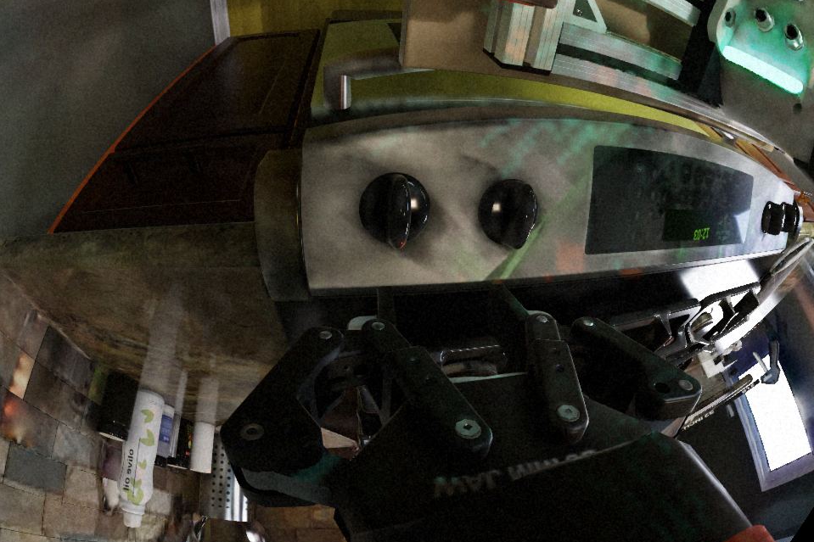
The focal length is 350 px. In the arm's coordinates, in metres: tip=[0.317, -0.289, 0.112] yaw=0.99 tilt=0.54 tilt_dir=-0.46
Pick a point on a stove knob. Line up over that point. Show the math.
Stove knob: pixel (403, 207)
Going straight down, the gripper lands at: (417, 207)
Error right in the picture ≈ -0.012 m
Error up in the picture ≈ 0.014 m
Picture right, in the arm's axes = (cos(yaw), sin(yaw)) = (cos(0.99), sin(0.99)) = (0.549, 0.836)
Picture up, in the arm's axes = (-sin(yaw), cos(yaw)) = (-0.836, 0.549)
Move = error right × picture right + error up × picture up = -0.012 × (0.549, 0.836) + 0.014 × (-0.836, 0.549) = (-0.018, -0.002) m
Target = tip + move = (0.317, -0.289) + (-0.018, -0.002) = (0.299, -0.291) m
Length of the move = √((-0.018)² + (-0.002)²) = 0.018 m
Already lined up (within 0.02 m)? 0.018 < 0.02, so yes
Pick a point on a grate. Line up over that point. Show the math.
Grate: pixel (620, 324)
Going straight down, the gripper lands at: (417, 207)
Error right in the picture ≈ 0.222 m
Error up in the picture ≈ -0.123 m
Picture right, in the arm's axes = (cos(yaw), sin(yaw)) = (cos(0.99), sin(0.99)) = (0.549, 0.836)
Picture up, in the arm's axes = (-sin(yaw), cos(yaw)) = (-0.836, 0.549)
Move = error right × picture right + error up × picture up = 0.222 × (0.549, 0.836) + (-0.123) × (-0.836, 0.549) = (0.225, 0.118) m
Target = tip + move = (0.317, -0.289) + (0.225, 0.118) = (0.542, -0.171) m
Length of the move = √(0.225² + 0.118²) = 0.254 m
Already lined up (within 0.02 m)? 0.254 ≥ 0.02, so no
